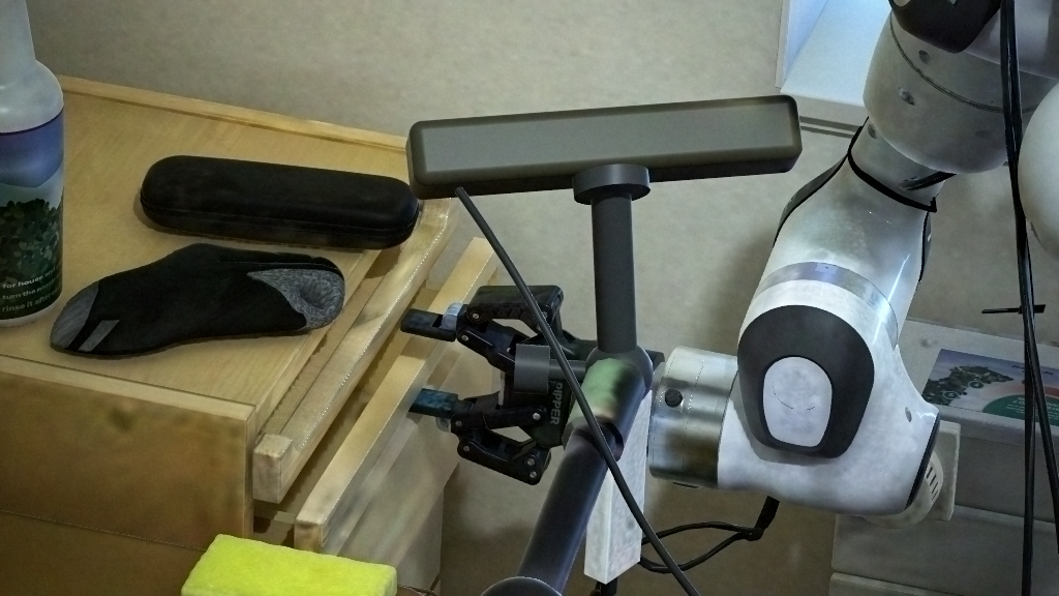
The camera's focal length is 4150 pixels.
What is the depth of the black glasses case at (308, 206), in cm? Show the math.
Real size ≈ 18.4 cm
Opposite edges: (140, 189), (417, 218)
Size in the image = sqrt((417 - 140)^2 + (218 - 189)^2) = 279 px
Depth = focal length * real size / size in the image = 4150 * 18.4 / 279 = 273.7 cm
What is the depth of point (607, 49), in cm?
292.4
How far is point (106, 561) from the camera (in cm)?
248.2
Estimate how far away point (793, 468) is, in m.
2.65
